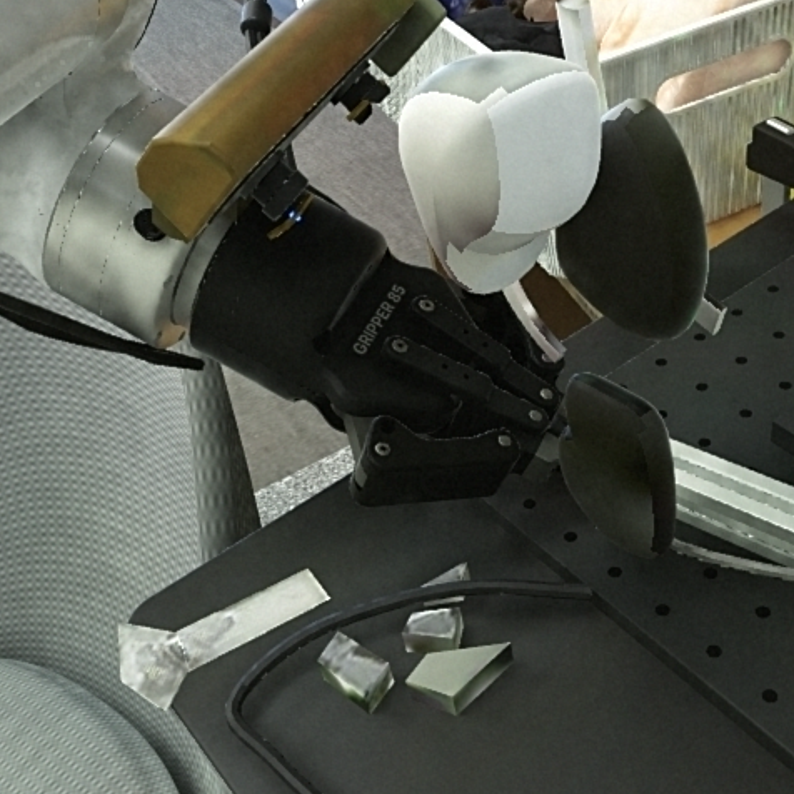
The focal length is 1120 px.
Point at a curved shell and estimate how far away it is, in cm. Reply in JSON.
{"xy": [522, 120], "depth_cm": 23.2}
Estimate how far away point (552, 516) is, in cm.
45.3
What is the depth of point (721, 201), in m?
0.778
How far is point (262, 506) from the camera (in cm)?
163.4
